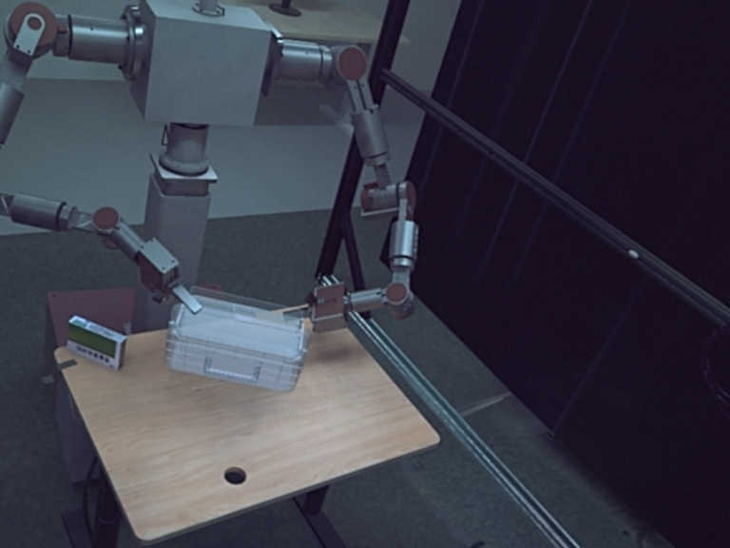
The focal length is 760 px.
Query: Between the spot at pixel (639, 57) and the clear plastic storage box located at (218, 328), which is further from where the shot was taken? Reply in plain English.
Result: From the camera's viewpoint, the farther of the clear plastic storage box located at (218, 328) and the spot at pixel (639, 57) is the spot at pixel (639, 57).
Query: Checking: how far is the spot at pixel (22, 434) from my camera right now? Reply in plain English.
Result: From the lens, the spot at pixel (22, 434) is about 2.36 m away.
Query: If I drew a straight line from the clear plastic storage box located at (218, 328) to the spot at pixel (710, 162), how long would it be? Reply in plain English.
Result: A straight line from the clear plastic storage box located at (218, 328) to the spot at pixel (710, 162) would be 1.65 m long.
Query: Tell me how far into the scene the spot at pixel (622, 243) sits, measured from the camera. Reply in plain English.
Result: The distance between the camera and the spot at pixel (622, 243) comes out to 2.19 m.
